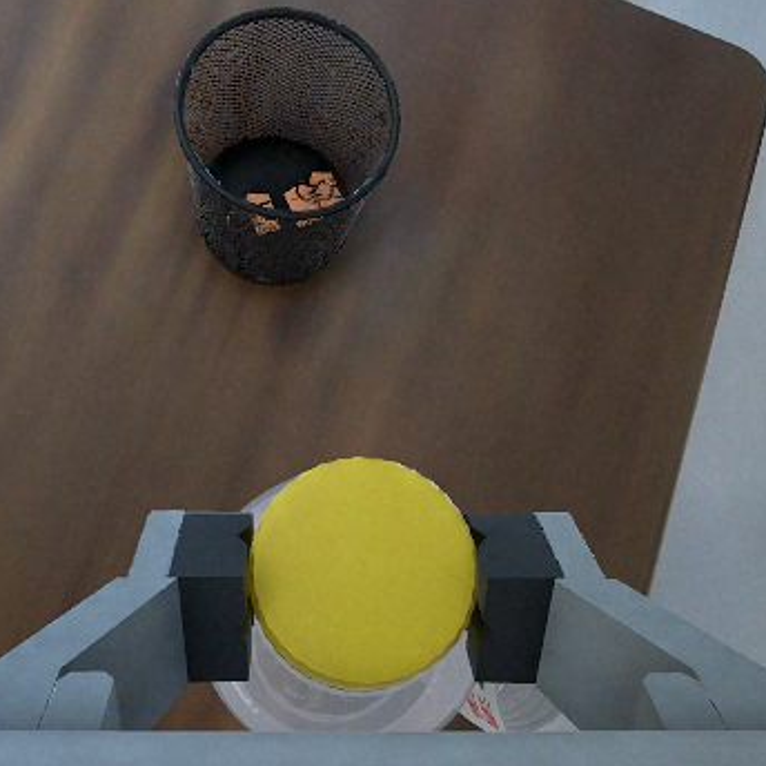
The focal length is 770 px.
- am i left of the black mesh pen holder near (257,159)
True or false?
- False
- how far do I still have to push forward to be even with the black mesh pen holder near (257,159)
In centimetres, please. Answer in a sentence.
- For the fingertips to be even with the black mesh pen holder near (257,159), the arm must advance 33.1 cm.
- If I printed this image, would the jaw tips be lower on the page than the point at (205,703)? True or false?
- False.
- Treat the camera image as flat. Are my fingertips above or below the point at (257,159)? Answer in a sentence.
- The fingertips appear below the point at (257,159) in the camera image.
